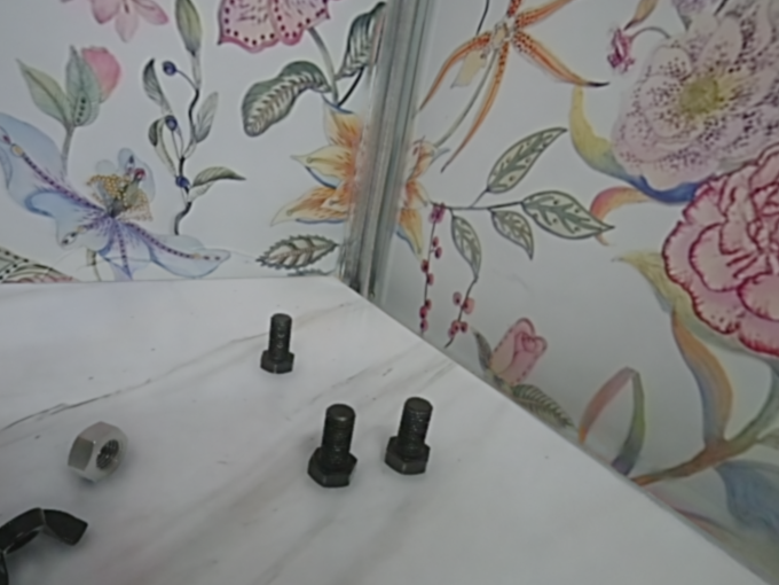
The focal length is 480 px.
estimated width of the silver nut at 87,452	2.5 centimetres
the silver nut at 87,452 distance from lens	21.5 centimetres
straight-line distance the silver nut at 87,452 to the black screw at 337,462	11.4 centimetres
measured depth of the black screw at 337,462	24.4 centimetres
